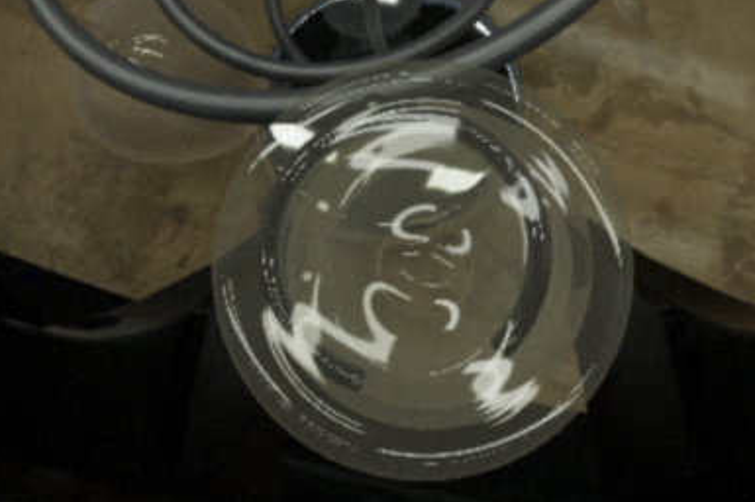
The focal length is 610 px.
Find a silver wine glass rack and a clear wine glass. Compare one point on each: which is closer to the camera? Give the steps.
Silver wine glass rack: at (422, 6), depth ≈ 31.5 cm
Clear wine glass: at (467, 285), depth ≈ 8.0 cm
Compare the depths: 8.0 < 31.5
Answer: clear wine glass
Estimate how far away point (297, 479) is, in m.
0.31
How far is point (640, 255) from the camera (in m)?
0.11
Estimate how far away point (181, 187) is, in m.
0.32
